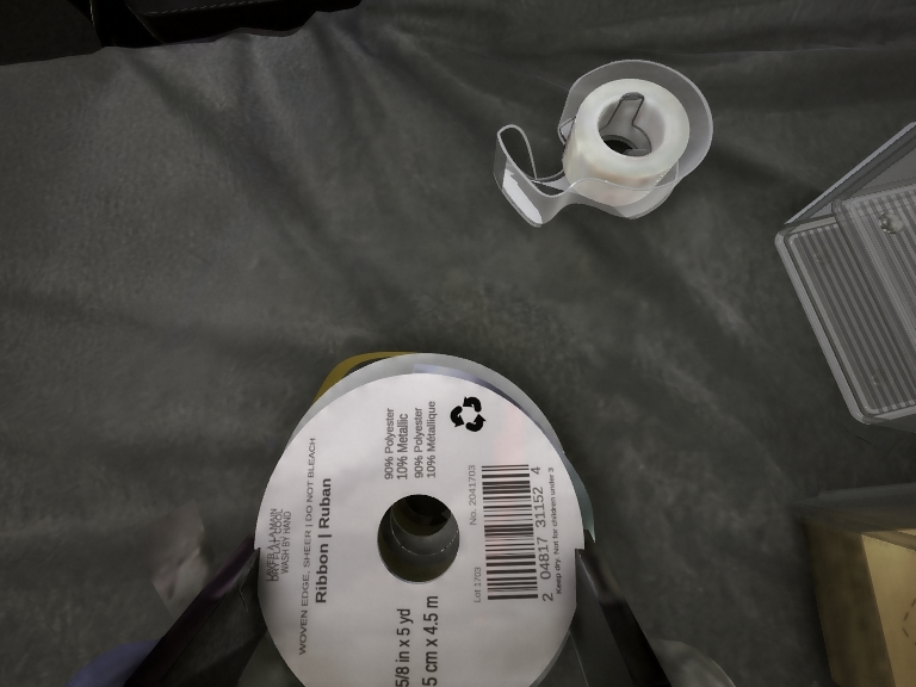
Query: Tell me how much farther the gripper must advance to line up with the clear tape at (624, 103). Reply in plain English.
Result: Roughly 0.057 metres ahead of the tips.
Query: Determine the left-right offset of the clear tape from the fingertips. Reply in plain English.
Result: Something like 0.076 metres to the right.
